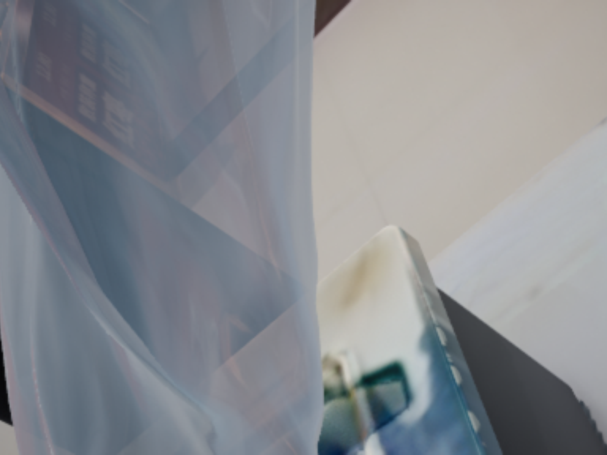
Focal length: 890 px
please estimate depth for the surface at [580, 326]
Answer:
19.8 inches
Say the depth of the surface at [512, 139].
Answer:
73.8 inches
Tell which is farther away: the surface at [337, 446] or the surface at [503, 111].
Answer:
the surface at [503, 111]
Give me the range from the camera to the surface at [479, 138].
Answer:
77.0 inches
